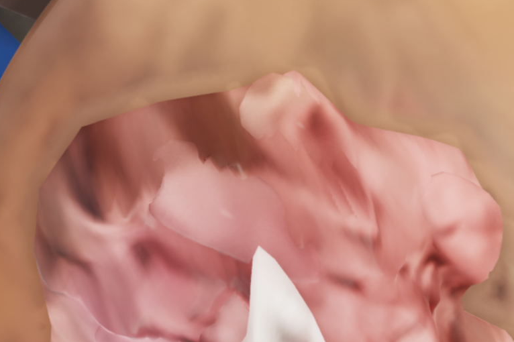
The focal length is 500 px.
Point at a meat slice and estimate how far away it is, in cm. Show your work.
Position in the image: (215, 210)
Edges: (218, 252), (258, 175)
Size in pixels = sqrt((258 - 218)^2 + (252 - 175)^2) = 87 px
Physical size: about 2.8 cm
Distance from the camera = focal length * physical size / size in pixels = 500 * 2.8 / 87 = 16.1 cm
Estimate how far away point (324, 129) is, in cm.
17.3
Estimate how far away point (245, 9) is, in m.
0.179
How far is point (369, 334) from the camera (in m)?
0.154
